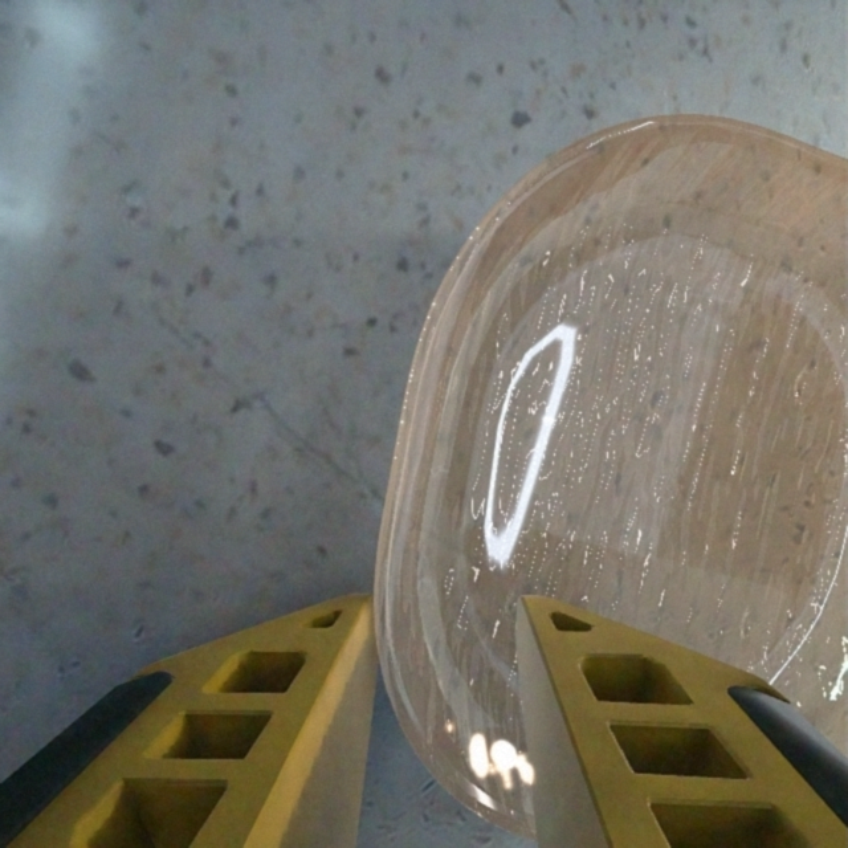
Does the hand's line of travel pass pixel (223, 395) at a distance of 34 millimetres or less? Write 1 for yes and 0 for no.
0
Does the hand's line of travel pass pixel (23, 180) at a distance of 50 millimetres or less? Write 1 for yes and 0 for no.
0
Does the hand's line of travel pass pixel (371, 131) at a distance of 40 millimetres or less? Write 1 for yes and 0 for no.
0
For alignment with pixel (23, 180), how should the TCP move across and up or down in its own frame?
Move 71 millimetres to the left and 73 millimetres up.
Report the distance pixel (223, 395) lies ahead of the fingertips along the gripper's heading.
Around 17 millimetres to go.
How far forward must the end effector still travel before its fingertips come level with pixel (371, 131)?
About 41 millimetres along the axis.
